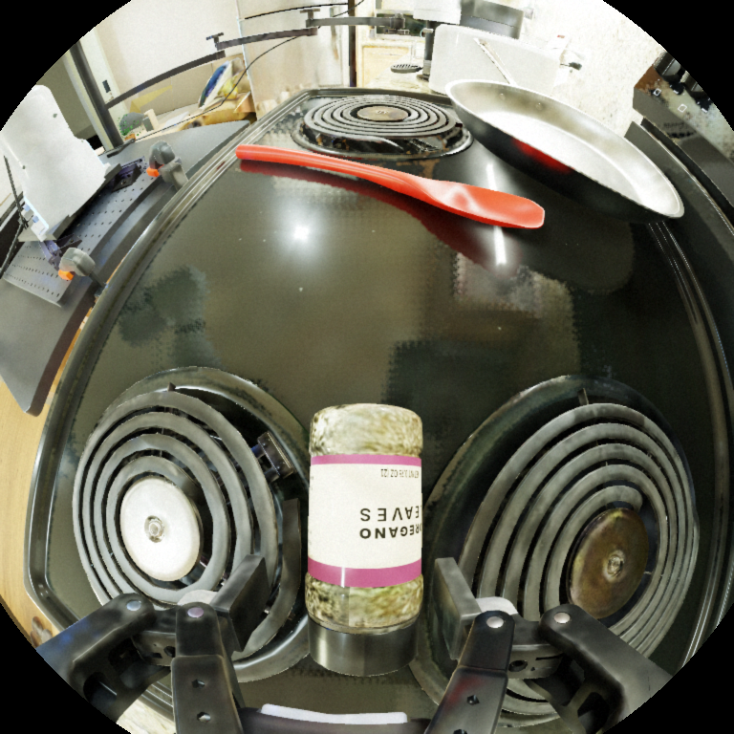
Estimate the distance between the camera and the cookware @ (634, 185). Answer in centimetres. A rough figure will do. 23
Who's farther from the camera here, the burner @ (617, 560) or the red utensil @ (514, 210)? red utensil
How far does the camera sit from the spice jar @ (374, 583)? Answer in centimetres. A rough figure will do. 8
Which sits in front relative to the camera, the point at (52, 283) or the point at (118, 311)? point at (118, 311)
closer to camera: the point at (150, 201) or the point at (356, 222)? point at (356, 222)
